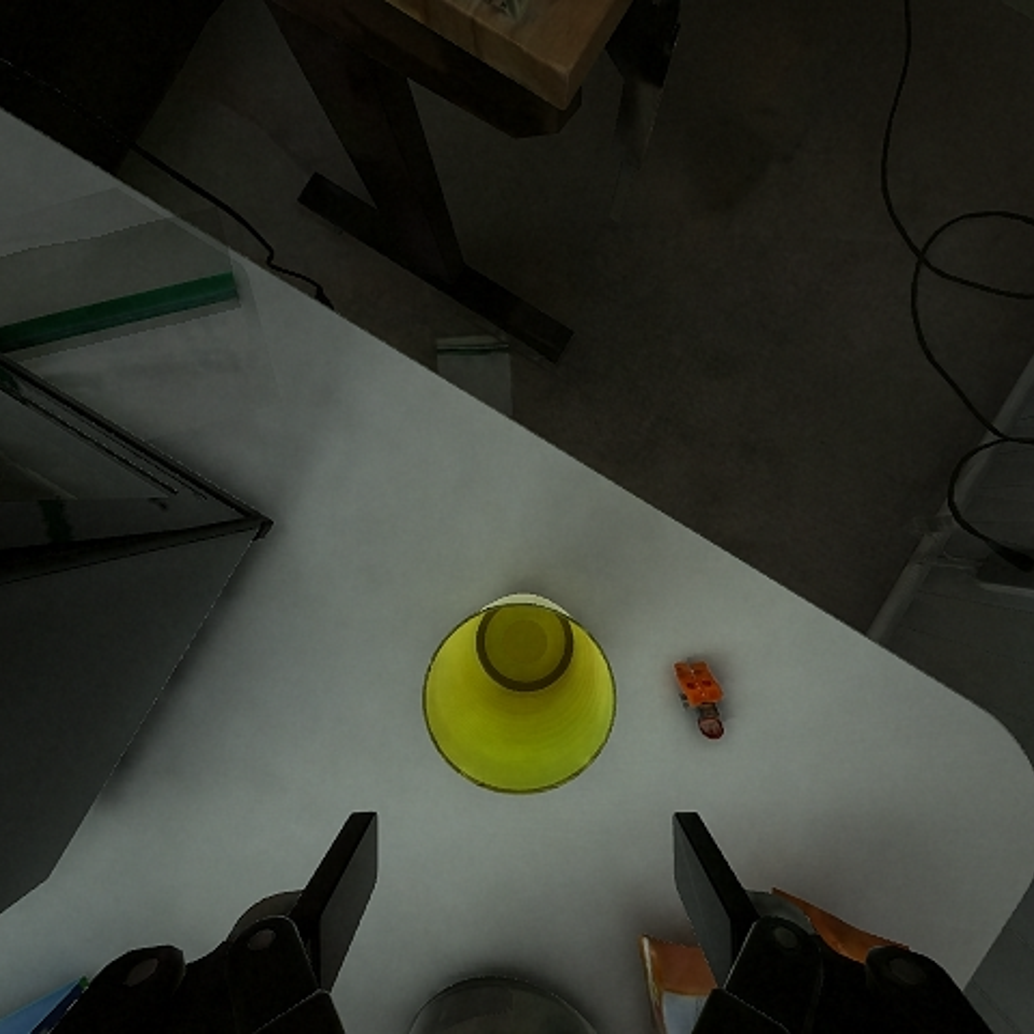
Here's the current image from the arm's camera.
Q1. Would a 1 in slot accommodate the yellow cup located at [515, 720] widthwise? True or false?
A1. false

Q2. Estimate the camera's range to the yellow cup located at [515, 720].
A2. ~23.3 cm

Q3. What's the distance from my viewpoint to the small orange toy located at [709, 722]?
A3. ~25.5 cm

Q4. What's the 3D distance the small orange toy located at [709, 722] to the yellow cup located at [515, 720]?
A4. ~11.0 cm

